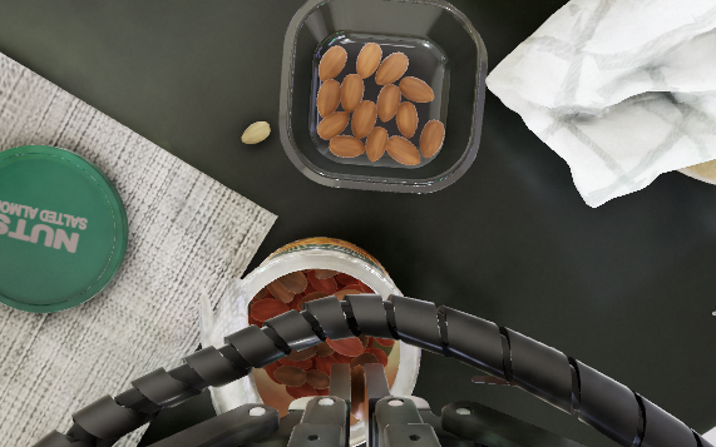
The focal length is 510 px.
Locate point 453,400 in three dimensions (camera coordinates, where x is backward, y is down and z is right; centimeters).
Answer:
(-27.9, 9.6, 5.2)

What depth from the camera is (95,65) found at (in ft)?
0.861

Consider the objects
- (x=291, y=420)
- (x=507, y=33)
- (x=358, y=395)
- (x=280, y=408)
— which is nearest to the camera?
(x=291, y=420)

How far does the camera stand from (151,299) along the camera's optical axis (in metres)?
0.268

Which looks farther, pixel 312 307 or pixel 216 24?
pixel 216 24

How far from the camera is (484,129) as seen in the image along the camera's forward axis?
10.68 inches

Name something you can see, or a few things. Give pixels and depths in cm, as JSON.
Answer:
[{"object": "almond", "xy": [405, 118], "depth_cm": 26.0}, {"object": "green lid", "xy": [6, 226], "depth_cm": 25.7}]

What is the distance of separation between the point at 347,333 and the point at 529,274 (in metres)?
0.183

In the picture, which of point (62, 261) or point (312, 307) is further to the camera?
point (62, 261)

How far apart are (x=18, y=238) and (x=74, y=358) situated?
6.9 centimetres

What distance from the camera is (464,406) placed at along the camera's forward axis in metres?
0.145

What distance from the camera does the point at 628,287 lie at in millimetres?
279

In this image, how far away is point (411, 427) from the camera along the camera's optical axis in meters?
0.123

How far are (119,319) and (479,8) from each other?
0.814 ft

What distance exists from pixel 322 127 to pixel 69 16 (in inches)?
5.57

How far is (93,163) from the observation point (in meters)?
0.261

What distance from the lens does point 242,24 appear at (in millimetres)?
264

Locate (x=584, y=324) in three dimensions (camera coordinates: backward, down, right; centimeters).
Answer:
(-27.9, 5.5, 12.2)
